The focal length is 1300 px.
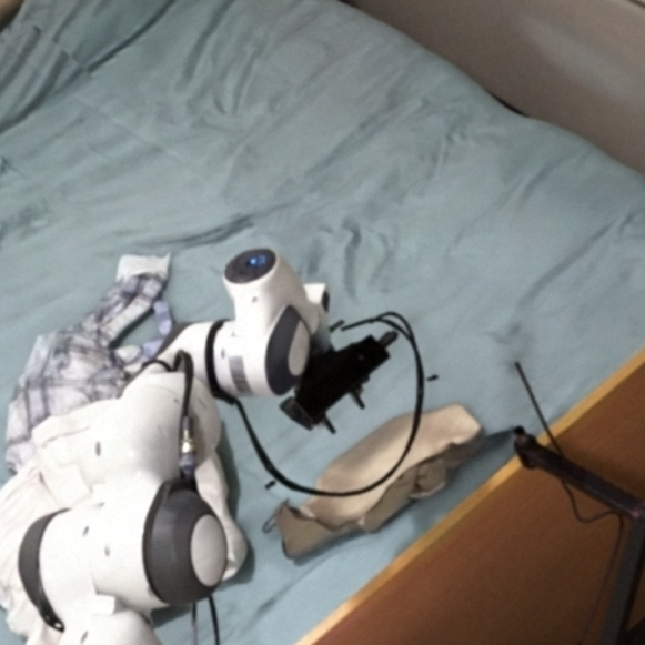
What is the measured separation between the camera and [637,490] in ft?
6.565

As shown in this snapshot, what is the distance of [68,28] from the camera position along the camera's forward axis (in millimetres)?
2895

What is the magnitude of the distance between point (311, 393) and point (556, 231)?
708mm

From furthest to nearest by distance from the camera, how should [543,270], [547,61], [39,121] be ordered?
[547,61] → [39,121] → [543,270]

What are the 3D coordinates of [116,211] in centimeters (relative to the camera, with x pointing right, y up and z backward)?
(-41.3, 22.1, -263.2)

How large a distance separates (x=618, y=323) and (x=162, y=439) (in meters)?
0.983

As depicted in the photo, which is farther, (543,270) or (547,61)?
(547,61)

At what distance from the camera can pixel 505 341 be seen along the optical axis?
211.3 cm

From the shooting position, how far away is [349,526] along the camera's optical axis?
1978mm

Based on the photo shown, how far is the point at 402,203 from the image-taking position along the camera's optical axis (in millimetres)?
2390

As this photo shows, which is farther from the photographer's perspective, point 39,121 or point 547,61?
point 547,61

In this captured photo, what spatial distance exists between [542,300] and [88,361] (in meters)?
0.806

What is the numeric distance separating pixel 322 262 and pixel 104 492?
3.759 feet

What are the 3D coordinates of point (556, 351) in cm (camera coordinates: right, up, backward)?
(37.1, -4.6, -205.9)

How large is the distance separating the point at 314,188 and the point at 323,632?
102.1cm

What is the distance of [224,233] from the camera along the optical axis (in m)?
2.467

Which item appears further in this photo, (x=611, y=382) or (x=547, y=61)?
(x=547, y=61)

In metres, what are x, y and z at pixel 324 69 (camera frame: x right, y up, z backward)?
(0.005, 0.513, -2.689)

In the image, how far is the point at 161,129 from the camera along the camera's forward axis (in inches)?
108.11

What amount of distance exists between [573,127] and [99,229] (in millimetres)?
1258

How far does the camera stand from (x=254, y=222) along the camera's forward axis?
2.458 metres

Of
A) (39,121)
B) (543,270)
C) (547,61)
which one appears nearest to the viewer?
(543,270)

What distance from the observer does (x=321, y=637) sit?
1715 millimetres
